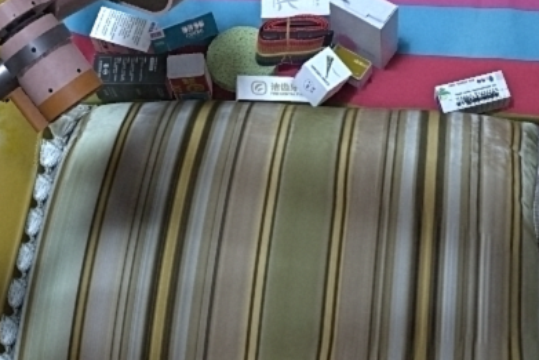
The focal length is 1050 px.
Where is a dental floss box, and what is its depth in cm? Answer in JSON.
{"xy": [279, 87], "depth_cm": 113.1}
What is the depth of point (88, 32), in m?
1.189
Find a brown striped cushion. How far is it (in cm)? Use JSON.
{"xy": [195, 228], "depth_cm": 99.9}
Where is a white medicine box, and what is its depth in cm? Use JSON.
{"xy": [128, 26], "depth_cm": 115.6}
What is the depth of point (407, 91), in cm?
114.1
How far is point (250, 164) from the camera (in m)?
1.034
